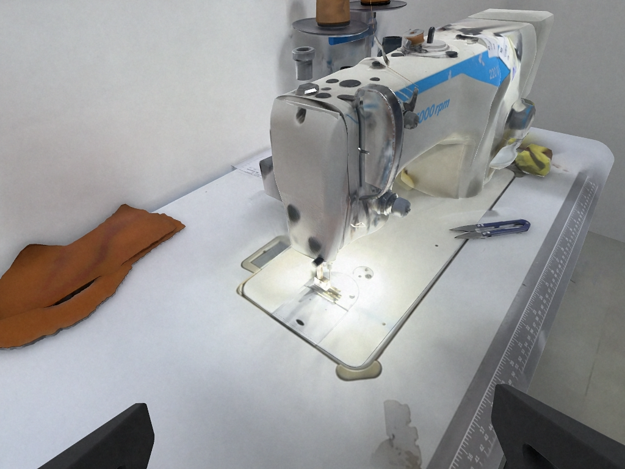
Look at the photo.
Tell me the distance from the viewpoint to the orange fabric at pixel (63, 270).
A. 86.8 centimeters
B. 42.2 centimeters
B
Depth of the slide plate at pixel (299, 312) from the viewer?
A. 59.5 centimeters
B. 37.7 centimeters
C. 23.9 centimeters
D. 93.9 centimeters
B
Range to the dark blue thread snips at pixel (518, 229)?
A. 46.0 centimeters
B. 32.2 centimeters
A
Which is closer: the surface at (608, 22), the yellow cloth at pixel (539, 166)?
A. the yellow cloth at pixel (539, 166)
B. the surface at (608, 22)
A
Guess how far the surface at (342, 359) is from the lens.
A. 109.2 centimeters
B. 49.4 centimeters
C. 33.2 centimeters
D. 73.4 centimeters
C
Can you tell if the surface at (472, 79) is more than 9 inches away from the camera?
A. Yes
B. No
A
